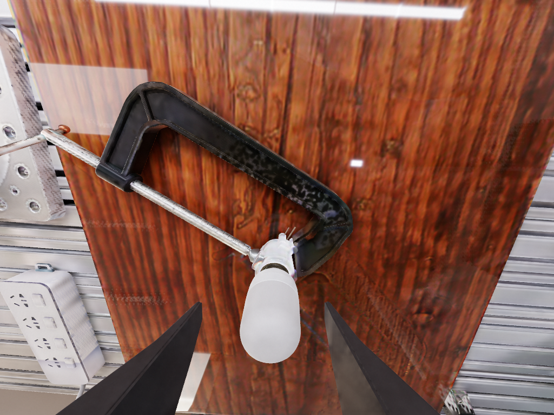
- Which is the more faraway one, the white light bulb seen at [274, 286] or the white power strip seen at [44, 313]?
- the white power strip
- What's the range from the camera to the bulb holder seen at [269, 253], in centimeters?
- approximately 18.4 centimeters
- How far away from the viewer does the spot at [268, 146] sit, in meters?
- approximately 0.200 meters
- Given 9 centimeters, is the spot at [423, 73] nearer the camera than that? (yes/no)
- no
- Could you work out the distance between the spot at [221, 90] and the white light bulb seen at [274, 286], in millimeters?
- approximately 214 millimeters
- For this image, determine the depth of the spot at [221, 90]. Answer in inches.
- approximately 7.3 inches
